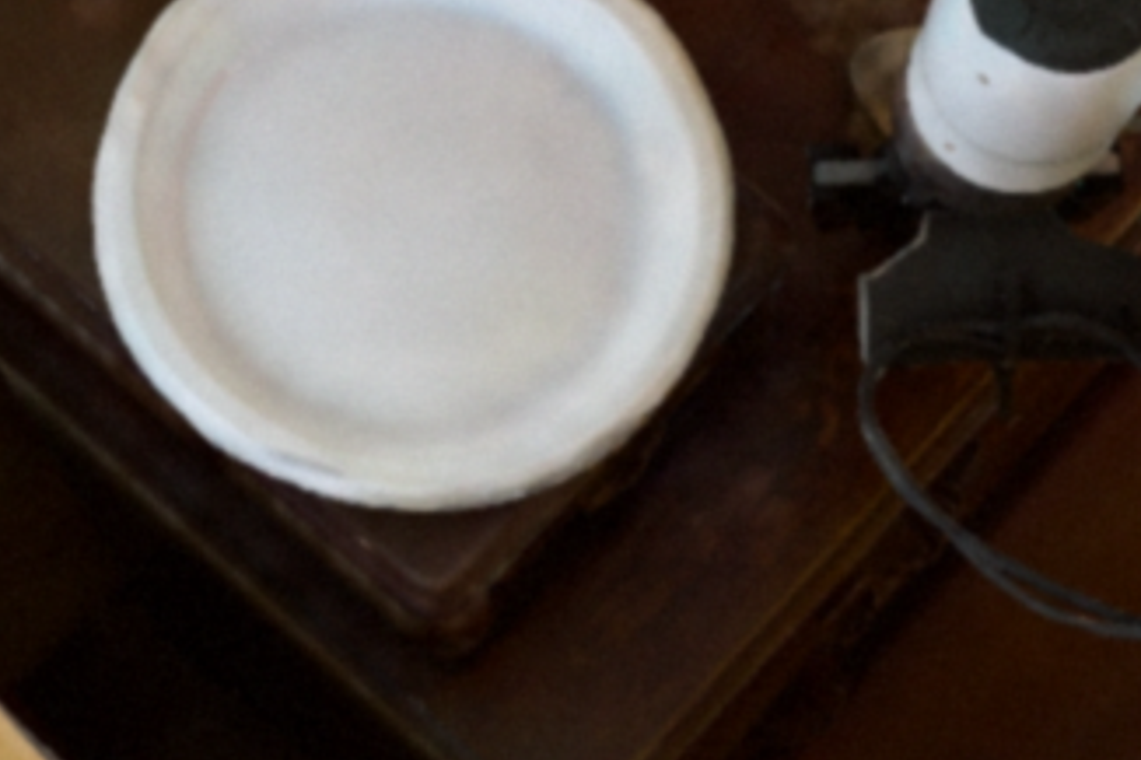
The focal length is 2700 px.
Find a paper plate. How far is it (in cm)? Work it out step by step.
Location: (498, 257)
Opposite edges: (94, 213), (735, 213)
Size in the image = 735 - 94 = 641 px
Actual size ≈ 26.2 cm
Distance from the camera = focal length * actual size / size in the image = 2700 * 26.2 / 641 = 110.4 cm
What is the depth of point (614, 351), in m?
1.13
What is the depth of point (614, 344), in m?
1.13
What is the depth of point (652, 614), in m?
1.25
